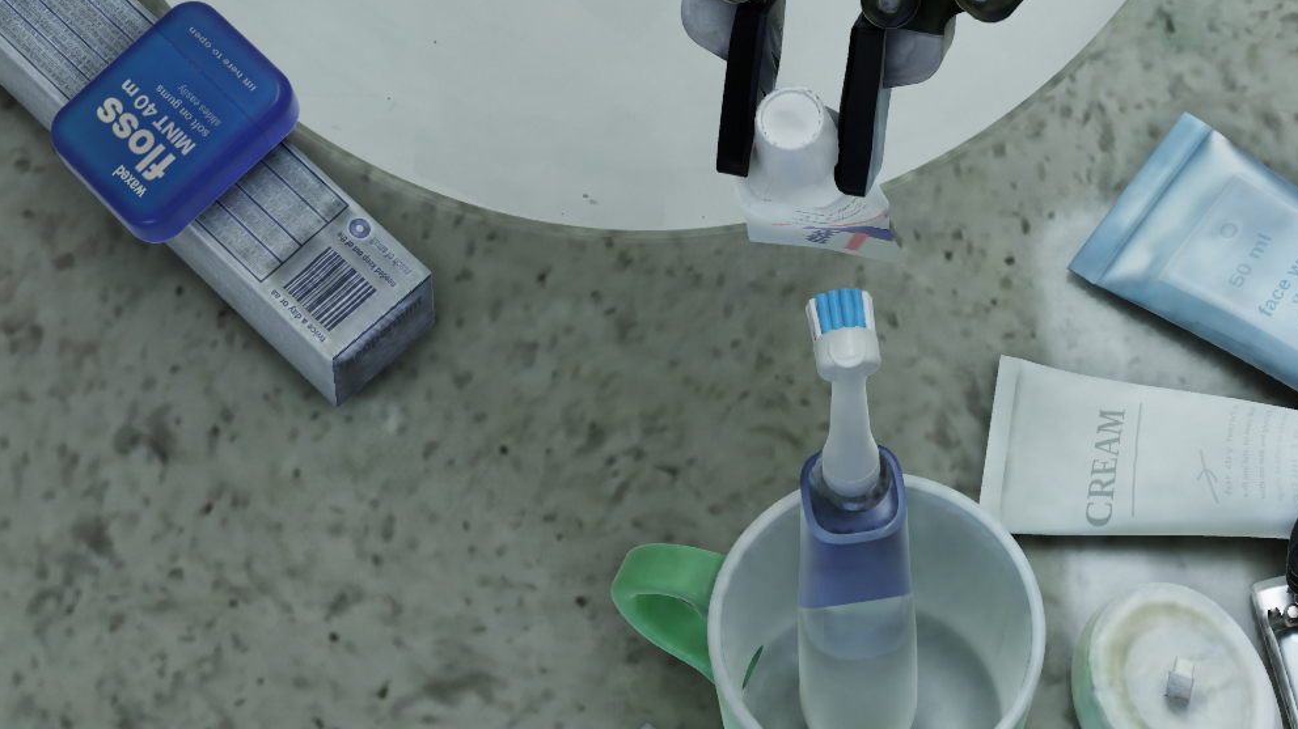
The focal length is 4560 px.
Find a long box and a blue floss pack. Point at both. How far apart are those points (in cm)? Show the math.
Long box: at (273, 257), depth ≈ 112.9 cm
Blue floss pack: at (135, 136), depth ≈ 112.5 cm
Gap across the image ≈ 4.5 cm
Depth gap = 112.9 - 112.5 = 0.4 cm
Total distance = √(gap across the image² + depth gap²) = √(4.5² + 0.4²) = 4.5 cm
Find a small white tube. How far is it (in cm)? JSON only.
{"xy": [837, 221], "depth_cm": 97.1}
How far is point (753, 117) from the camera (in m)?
0.943
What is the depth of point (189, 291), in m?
1.156
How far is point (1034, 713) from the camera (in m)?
1.110
